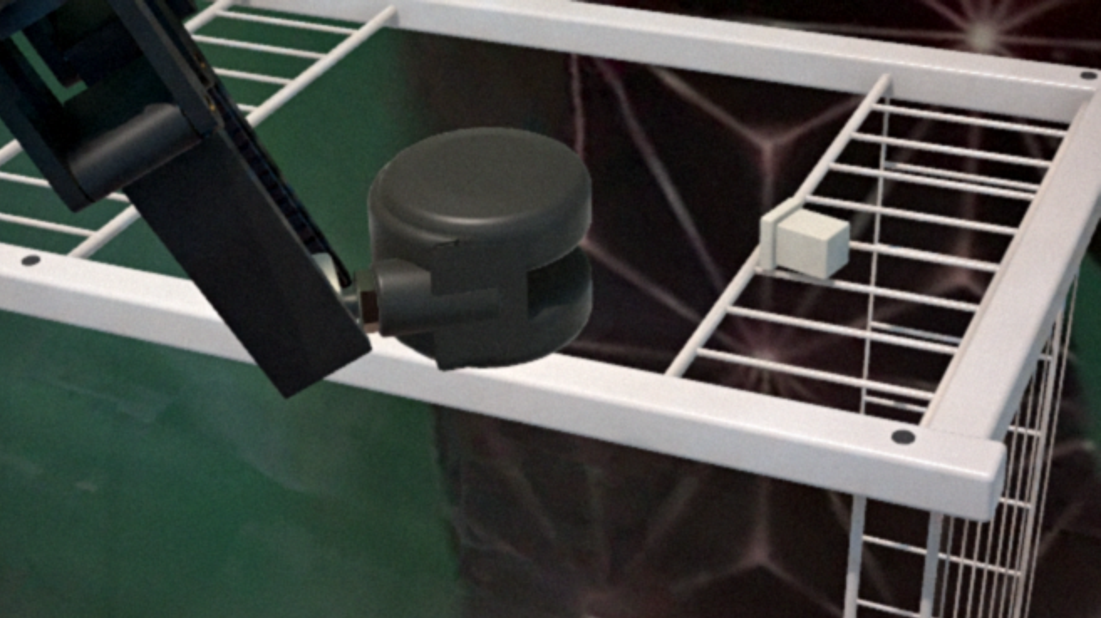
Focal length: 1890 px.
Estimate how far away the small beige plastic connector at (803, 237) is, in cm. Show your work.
Physical size ≈ 2.9 cm
Edge pixels: (760, 231), (849, 245)
Size in pixels = √((849 - 760)² + (245 - 231)²) = 90 px
Depth = focal length × physical size / size in pixels = 1890 × 2.9 / 90 = 60.9 cm
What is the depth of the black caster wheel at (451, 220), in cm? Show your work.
Physical size ≈ 5.8 cm
Edge pixels: (451, 132), (451, 370)
Size in pixels = 370 - 132 = 238 px
Depth = focal length × physical size / size in pixels = 1890 × 5.8 / 238 = 46.1 cm
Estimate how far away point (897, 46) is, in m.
0.752
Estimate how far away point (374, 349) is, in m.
0.578
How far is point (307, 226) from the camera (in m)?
0.429
